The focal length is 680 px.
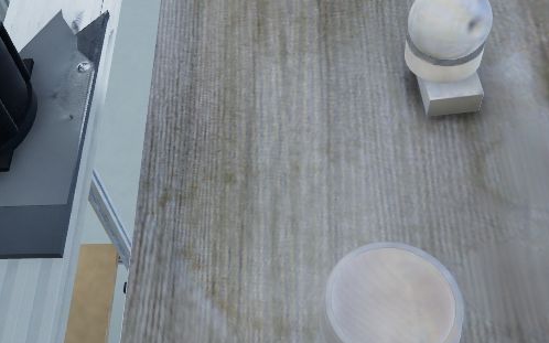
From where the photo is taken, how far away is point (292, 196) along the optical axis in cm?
37.9

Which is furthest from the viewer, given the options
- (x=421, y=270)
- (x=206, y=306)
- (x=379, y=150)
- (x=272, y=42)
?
(x=272, y=42)

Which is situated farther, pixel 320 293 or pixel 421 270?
pixel 320 293

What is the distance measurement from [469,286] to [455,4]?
142mm

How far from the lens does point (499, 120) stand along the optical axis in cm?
39.9

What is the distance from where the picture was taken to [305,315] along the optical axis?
341 millimetres

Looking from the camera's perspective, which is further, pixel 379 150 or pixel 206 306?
pixel 379 150

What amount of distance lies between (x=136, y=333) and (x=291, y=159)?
5.11 inches

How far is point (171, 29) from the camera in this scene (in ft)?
1.50

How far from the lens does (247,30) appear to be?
452 mm

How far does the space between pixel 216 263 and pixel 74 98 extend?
0.14 metres

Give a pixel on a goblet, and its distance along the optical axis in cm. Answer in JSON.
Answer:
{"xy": [393, 307], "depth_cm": 27.1}

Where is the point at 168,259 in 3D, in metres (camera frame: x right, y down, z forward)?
(-0.057, 0.047, 0.362)

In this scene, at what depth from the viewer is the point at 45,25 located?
0.45 meters

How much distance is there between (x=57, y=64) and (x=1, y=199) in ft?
0.34

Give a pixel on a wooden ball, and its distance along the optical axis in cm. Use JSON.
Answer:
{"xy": [441, 10], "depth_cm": 36.4}

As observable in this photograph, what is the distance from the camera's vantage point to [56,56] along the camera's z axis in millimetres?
435

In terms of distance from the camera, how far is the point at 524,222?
1.192 feet

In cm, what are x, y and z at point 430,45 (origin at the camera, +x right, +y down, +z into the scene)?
(8.1, -6.7, 37.4)
